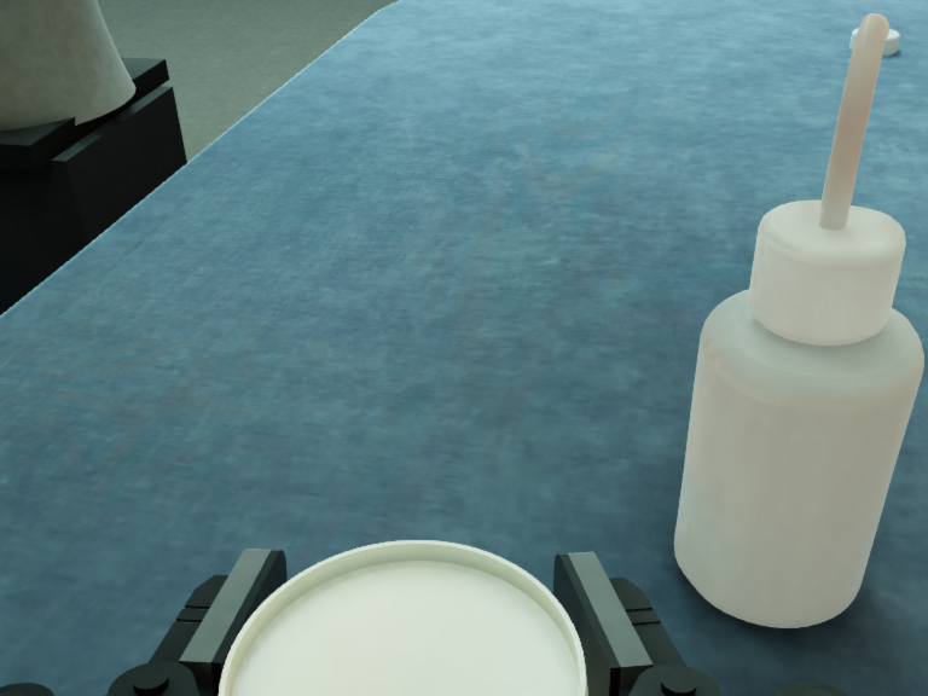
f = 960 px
Query: Determine whether the gripper is lined up with the white wash bottle located at column 764, row 470 to a tolerance of 3.6 centimetres. True or false?
Result: false
Query: Tell me the along-axis distance from the gripper's tips to the white wash bottle located at column 764, row 470. (Unit: cm) Answer in a sentence.
Result: That'd be 5.3 centimetres.
